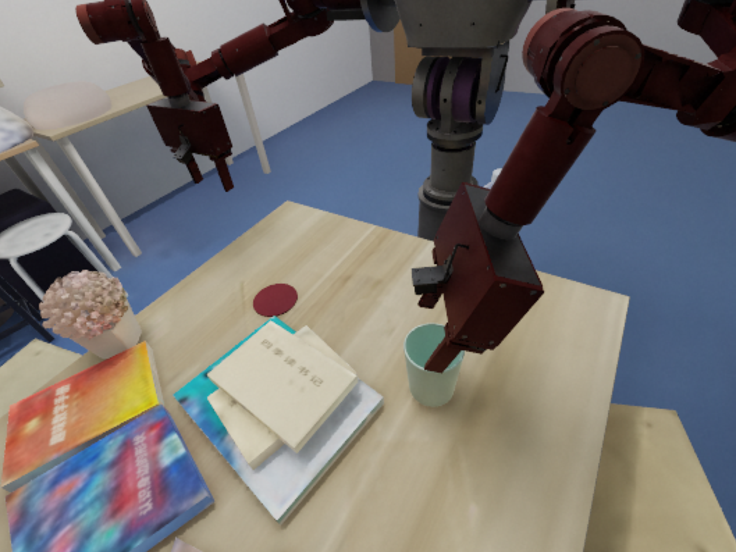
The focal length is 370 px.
**Say whether the orange book at [80, 419] is located less than 38 inches from the camera that shot this.
[A] Yes [B] No**
[A] Yes

**Estimate depth: the pink flowers at [93, 305].
[A] 54.4 inches [B] 34.3 inches [C] 21.6 inches**
[C] 21.6 inches

**I want the one farther from the camera, the spot at [528, 281] or the cream notepad at [285, 377].
[A] the spot at [528, 281] [B] the cream notepad at [285, 377]**
[B] the cream notepad at [285, 377]

**Which has the lower depth value, the spot at [48, 428] or the blue book at [57, 523]?
[A] the spot at [48, 428] [B] the blue book at [57, 523]**
[B] the blue book at [57, 523]

**Measure the cream notepad at [285, 377] to the pink flowers at [93, 305], straight line.
[A] 12.8 inches [B] 22.8 inches**
[A] 12.8 inches

